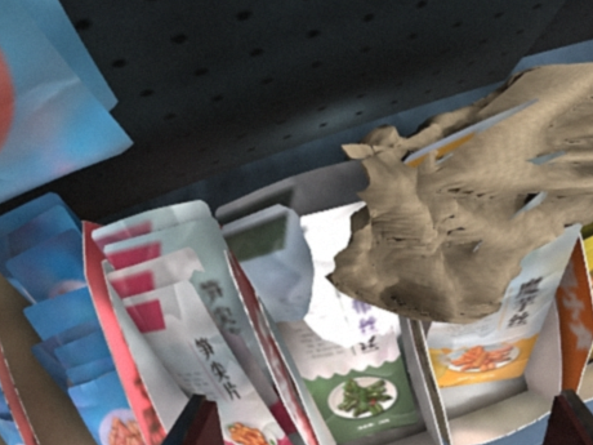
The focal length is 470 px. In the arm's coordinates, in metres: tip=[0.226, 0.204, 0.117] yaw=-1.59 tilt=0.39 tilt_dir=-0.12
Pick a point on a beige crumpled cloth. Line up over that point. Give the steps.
Beige crumpled cloth: at (489, 182)
Where the gripper would land: (362, 355)
Error right in the image ≈ 0.045 m
Error up in the image ≈ 0.077 m
Image right, in the arm's axes = (cos(yaw), sin(yaw)) = (cos(-1.59), sin(-1.59)) = (-0.019, -1.000)
Image up, in the arm's axes = (-sin(yaw), cos(yaw)) = (1.000, -0.019)
Move = error right · image right + error up · image up = 0.045 · (-0.019, -1.000) + 0.077 · (1.000, -0.019) = (0.076, -0.046) m
New position = tip + move = (0.226, 0.204) + (0.076, -0.046) = (0.302, 0.158) m
Distance to move = √(0.076² + (-0.046)²) = 0.089 m
Lined up before the move (within 0.02 m)? 0.089 ≥ 0.02, so no
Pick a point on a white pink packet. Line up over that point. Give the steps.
White pink packet: at (173, 311)
Where the gripper would land: (362, 355)
Error right in the image ≈ -0.094 m
Error up in the image ≈ 0.024 m
Image right, in the arm's axes = (cos(yaw), sin(yaw)) = (cos(-1.59), sin(-1.59)) = (-0.019, -1.000)
Image up, in the arm's axes = (-sin(yaw), cos(yaw)) = (1.000, -0.019)
Move = error right · image right + error up · image up = -0.094 · (-0.019, -1.000) + 0.024 · (1.000, -0.019) = (0.026, 0.094) m
New position = tip + move = (0.226, 0.204) + (0.026, 0.094) = (0.252, 0.298) m
Distance to move = √(0.026² + 0.094²) = 0.098 m
Lined up before the move (within 0.02 m)? 0.098 ≥ 0.02, so no
